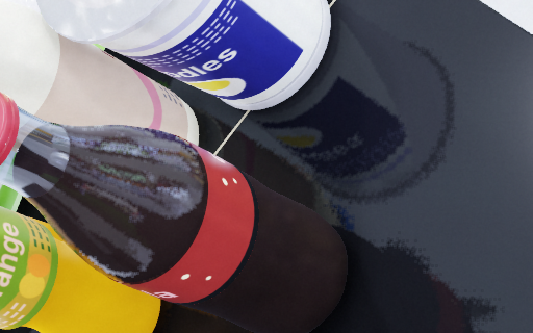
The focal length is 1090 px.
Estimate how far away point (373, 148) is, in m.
0.47
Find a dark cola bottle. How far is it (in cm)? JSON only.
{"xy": [156, 234], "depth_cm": 36.4}
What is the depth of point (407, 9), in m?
0.48
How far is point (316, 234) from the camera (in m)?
0.43
